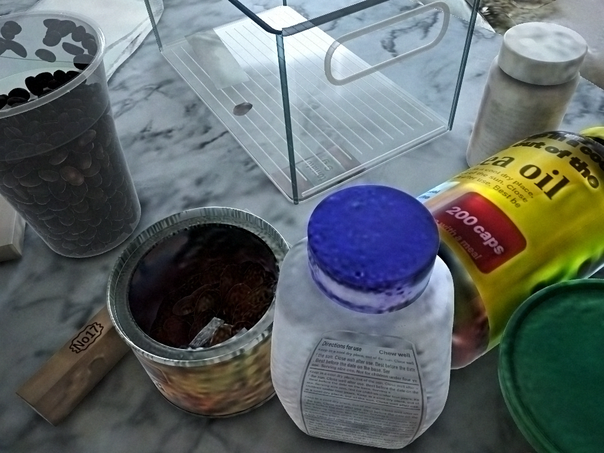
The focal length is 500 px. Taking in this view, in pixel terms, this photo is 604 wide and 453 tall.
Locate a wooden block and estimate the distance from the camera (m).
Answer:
[72,362], 0.243 m

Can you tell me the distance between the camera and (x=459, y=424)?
0.789 feet

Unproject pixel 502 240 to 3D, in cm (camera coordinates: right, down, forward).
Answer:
(8.7, 0.6, 21.6)

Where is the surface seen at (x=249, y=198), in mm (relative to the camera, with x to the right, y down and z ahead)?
(-37, -19, 345)

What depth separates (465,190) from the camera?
23.5 centimetres

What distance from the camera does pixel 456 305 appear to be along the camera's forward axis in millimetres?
205

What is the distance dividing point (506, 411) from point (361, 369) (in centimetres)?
11.7

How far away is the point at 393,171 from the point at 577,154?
0.435 ft

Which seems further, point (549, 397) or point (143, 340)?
point (143, 340)

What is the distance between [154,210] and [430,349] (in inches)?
9.39

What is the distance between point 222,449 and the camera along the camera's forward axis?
23.8 cm

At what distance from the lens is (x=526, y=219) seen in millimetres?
222

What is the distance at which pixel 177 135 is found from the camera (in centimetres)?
39.4

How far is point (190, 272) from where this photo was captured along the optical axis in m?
0.29

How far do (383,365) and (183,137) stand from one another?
11.07 inches

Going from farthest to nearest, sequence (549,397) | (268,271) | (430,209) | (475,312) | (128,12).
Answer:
(128,12), (268,271), (430,209), (475,312), (549,397)

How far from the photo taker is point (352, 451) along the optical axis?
0.771ft

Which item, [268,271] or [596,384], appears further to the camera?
[268,271]
